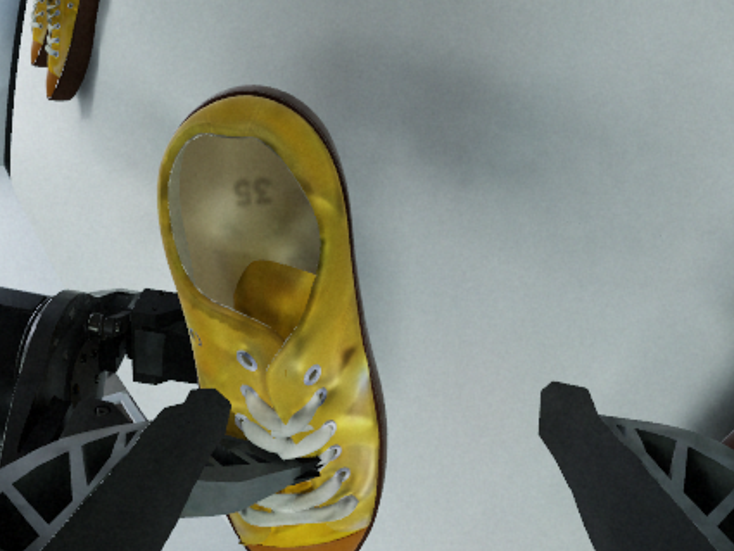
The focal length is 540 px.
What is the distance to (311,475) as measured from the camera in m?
0.189

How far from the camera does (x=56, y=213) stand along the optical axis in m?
0.776

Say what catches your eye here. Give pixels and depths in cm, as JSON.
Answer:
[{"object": "yellow sneaker", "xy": [280, 289], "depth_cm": 16.2}]

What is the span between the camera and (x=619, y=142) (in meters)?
0.223

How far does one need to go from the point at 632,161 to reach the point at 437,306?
138 millimetres

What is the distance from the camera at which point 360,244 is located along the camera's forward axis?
341 mm

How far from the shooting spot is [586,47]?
0.732 ft

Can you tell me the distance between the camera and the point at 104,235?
0.632 m

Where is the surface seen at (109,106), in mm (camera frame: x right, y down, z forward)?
(-312, -200, 573)

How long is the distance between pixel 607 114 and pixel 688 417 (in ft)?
0.493

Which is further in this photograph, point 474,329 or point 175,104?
point 175,104

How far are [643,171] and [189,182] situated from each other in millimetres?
194

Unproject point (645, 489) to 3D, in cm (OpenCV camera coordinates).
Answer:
(4.4, 3.5, 7.3)

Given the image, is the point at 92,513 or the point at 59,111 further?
the point at 59,111

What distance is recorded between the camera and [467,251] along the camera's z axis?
11.39 inches

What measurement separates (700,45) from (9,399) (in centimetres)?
31.5

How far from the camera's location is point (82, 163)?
0.660 metres

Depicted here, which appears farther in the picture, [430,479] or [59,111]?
[59,111]
